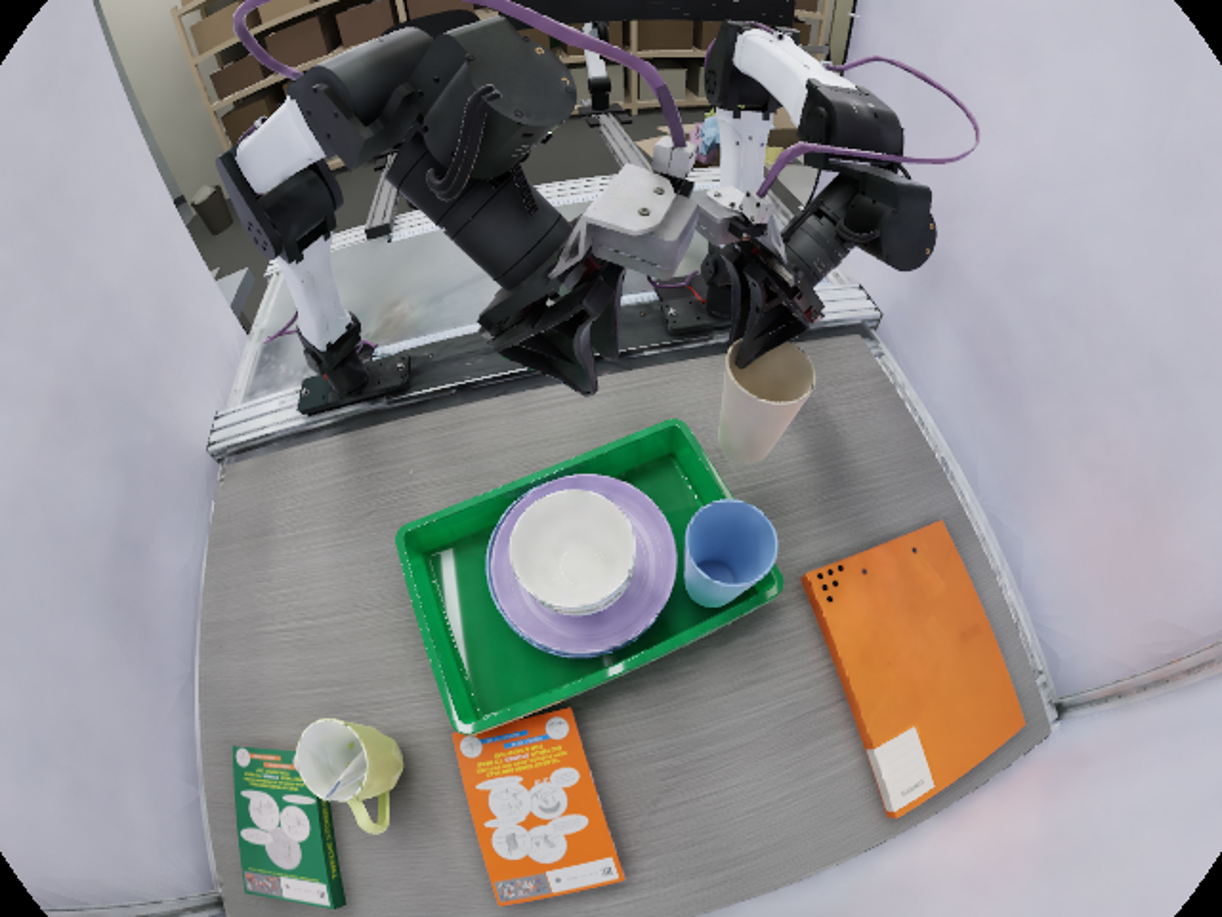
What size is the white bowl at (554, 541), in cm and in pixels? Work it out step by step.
Real size: about 12.1 cm
Edges: (510, 550), (635, 550)
Size in the image = 635 - 510 = 125 px
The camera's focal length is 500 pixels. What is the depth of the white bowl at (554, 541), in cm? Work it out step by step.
Depth = focal length * real size / size in the image = 500 * 12.1 / 125 = 48.4 cm
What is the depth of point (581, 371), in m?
0.34
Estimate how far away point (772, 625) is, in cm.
53.1
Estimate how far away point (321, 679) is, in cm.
49.9
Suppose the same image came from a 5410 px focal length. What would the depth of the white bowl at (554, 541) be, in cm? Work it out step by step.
Depth = focal length * real size / size in the image = 5410 * 12.1 / 125 = 523.7 cm
